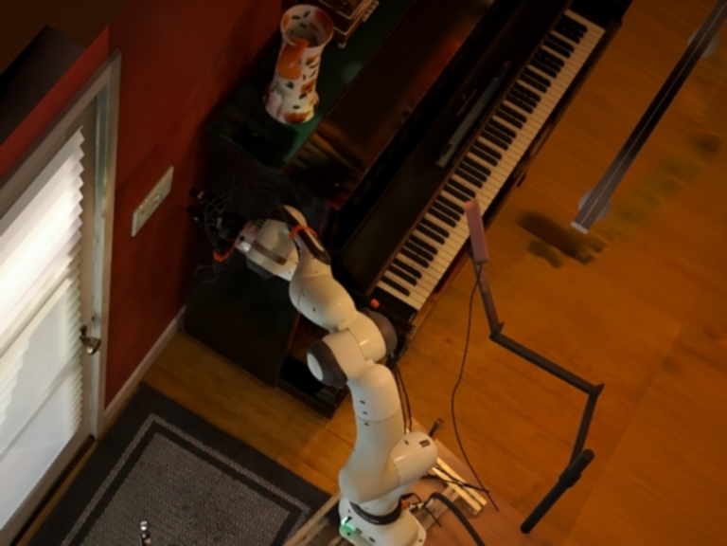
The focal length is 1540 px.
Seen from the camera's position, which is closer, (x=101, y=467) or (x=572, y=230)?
(x=101, y=467)

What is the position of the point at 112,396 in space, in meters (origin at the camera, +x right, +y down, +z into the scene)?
(-0.784, 0.385, 4.816)

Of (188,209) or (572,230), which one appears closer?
(188,209)

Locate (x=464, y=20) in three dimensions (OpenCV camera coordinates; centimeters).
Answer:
(27.5, -68.7, 420.5)

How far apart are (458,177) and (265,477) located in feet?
3.713

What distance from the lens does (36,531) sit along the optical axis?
4.684 metres

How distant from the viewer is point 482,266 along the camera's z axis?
12.867 ft

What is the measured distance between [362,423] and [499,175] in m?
1.319

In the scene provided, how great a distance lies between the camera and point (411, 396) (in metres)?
5.103

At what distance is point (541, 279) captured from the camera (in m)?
5.394

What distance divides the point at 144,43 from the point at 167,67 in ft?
0.784

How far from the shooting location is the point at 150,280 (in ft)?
14.460

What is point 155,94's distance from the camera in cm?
346.1

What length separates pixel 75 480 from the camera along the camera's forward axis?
476.8 centimetres

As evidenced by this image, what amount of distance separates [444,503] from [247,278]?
3.044ft

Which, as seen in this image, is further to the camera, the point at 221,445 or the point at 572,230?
the point at 572,230

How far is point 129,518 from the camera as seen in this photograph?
15.560 feet

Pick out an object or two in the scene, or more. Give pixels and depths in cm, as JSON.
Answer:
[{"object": "piano keyboard lid", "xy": [411, 185], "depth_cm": 444.5}]
